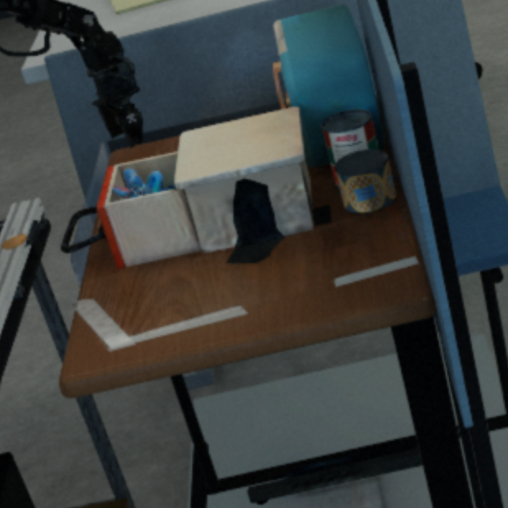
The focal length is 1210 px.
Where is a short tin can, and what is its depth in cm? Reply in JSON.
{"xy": [372, 189], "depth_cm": 140.7}
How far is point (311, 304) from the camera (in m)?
1.265
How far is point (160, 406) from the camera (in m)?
2.334
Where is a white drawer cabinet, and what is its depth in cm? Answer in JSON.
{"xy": [244, 184], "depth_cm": 137.7}
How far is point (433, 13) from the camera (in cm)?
178.7
